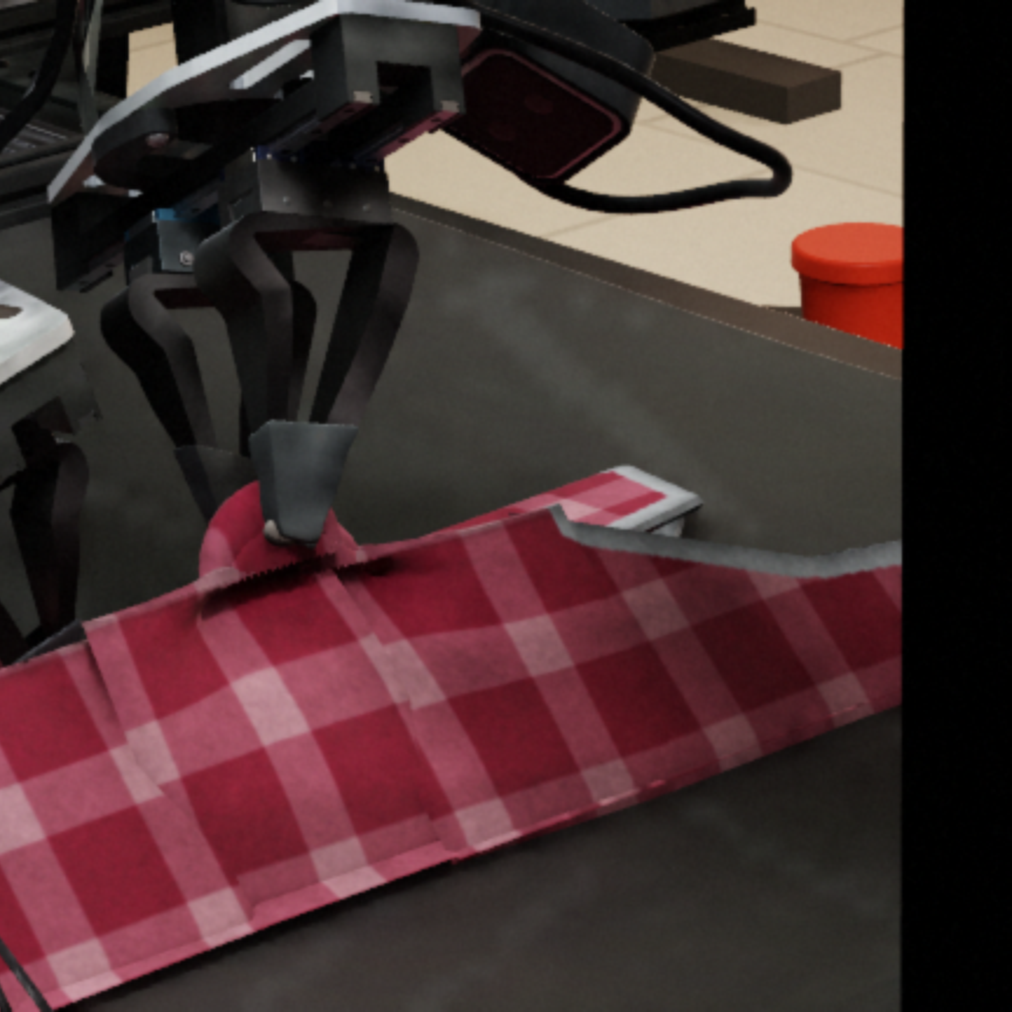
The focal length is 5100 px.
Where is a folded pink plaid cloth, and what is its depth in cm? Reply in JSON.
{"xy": [504, 619], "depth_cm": 125.9}
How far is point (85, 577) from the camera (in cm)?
141.0
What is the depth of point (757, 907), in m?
1.194
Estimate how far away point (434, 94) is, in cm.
120.8
